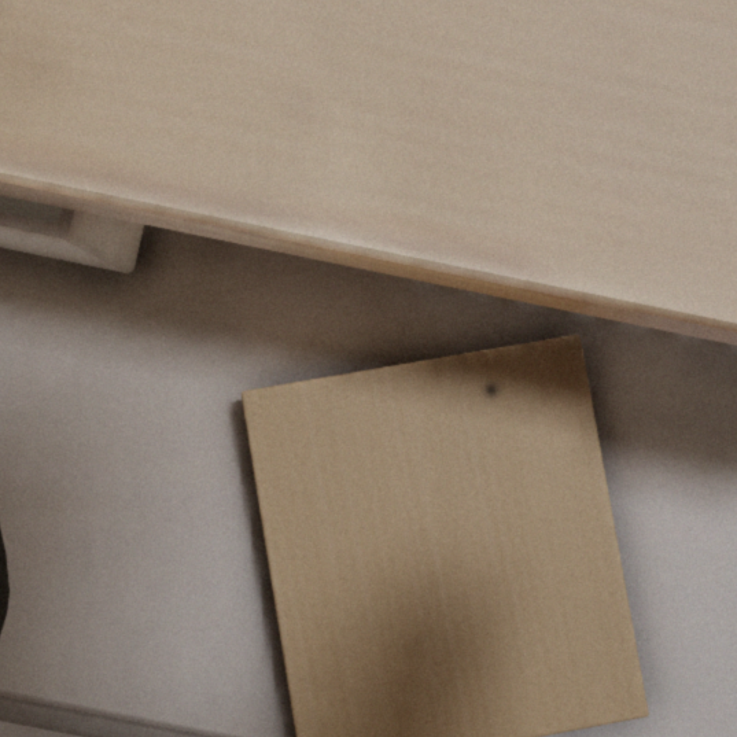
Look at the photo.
Q1. How far away does the small light wooden block located at <452, 529> sit from the point where this was shot, in cm?
A1. 18.7 centimetres.

Q2. Distance of the point at <408, 95> from the lens, in cm?
A2. 13.8 centimetres.

Q3. How far is the point at <590, 325> from where the picture was taken, in cm?
A3. 20.0 centimetres.

Q4. depth of the point at <464, 239>
Report lengths in cm.
A4. 13.7 centimetres.

Q5. Estimate the true distance between the small light wooden block located at <452, 529> and the point at <610, 99>. Report lengths in cm.
A5. 9.1 centimetres.

